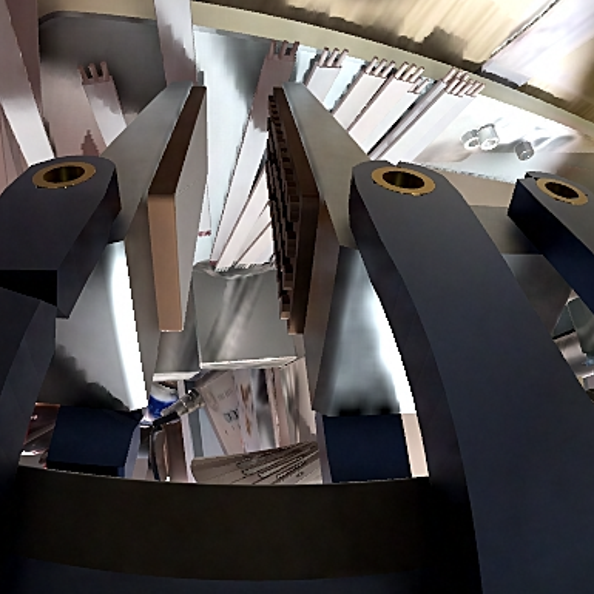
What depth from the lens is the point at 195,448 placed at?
1.440ft

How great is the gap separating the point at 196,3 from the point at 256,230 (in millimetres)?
88

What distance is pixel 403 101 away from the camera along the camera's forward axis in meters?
0.109

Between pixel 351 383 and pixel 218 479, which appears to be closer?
pixel 351 383

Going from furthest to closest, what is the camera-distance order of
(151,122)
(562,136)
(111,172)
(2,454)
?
(562,136) → (151,122) → (111,172) → (2,454)

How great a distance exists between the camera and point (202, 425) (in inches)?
17.70

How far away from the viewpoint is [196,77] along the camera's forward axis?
90 mm

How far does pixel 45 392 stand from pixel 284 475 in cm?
12.8

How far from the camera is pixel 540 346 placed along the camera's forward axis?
0.084ft

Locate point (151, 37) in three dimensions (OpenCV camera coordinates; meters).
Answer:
(-0.027, -0.049, 0.080)

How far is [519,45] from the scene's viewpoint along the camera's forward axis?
116 mm

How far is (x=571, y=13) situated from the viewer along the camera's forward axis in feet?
0.342

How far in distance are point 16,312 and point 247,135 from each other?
96mm

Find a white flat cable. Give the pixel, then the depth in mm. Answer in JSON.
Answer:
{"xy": [179, 16], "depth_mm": 74}

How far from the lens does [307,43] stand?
0.092 metres

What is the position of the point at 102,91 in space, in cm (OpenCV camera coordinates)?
(-3.9, -4.2, 8.6)

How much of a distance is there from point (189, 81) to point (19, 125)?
0.036m

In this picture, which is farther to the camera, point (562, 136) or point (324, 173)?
point (562, 136)
